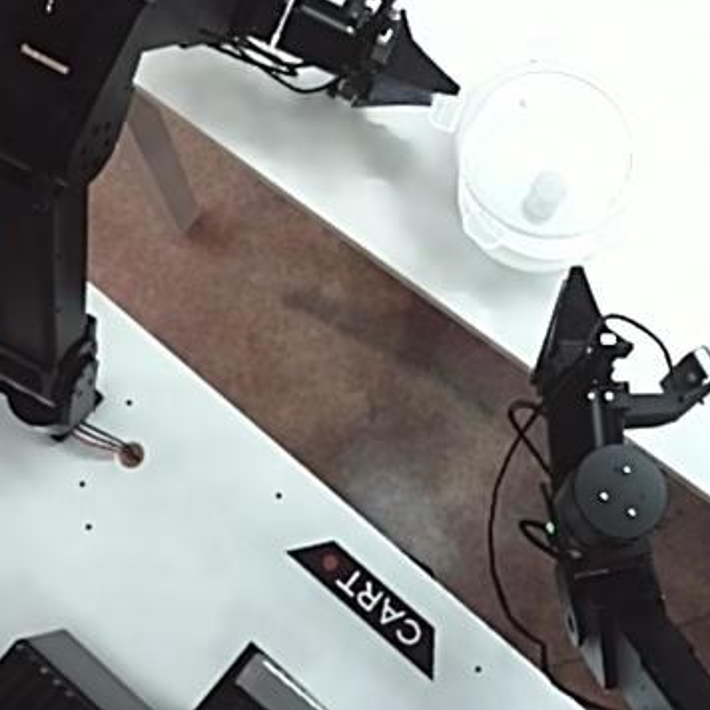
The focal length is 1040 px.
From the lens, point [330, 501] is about 90.7 centimeters away.
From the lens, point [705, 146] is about 97.1 centimeters away.
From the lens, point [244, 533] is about 90.1 centimeters away.
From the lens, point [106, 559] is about 89.6 centimeters away.
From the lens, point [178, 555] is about 89.7 centimeters away.
